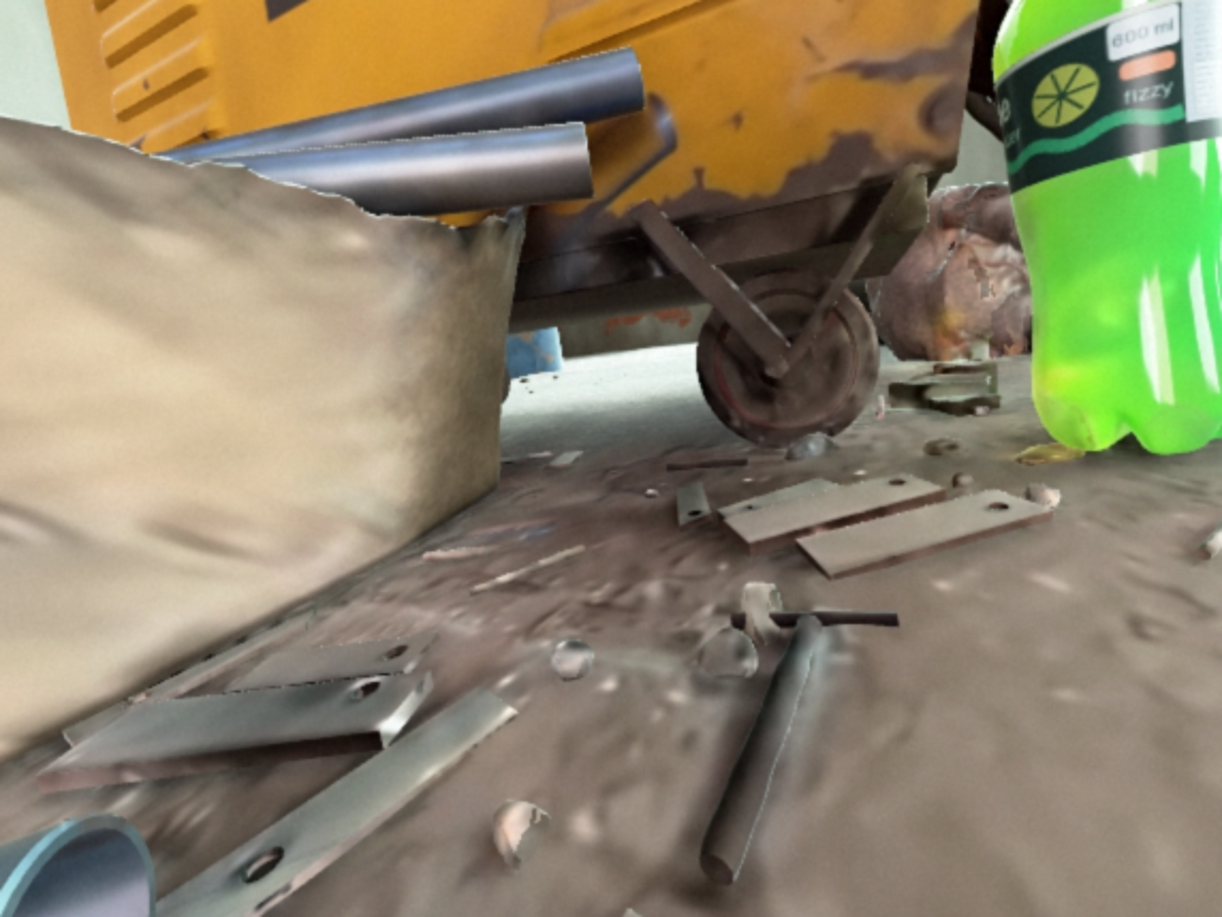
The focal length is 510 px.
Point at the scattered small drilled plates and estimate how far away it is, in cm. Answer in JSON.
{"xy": [99, 759], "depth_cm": 10.9}
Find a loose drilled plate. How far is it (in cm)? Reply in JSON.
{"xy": [184, 682], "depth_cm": 14.0}
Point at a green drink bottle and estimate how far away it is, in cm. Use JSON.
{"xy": [1135, 319], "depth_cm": 18.0}
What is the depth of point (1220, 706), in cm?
8.3
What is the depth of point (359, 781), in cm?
9.4
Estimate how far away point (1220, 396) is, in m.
0.175
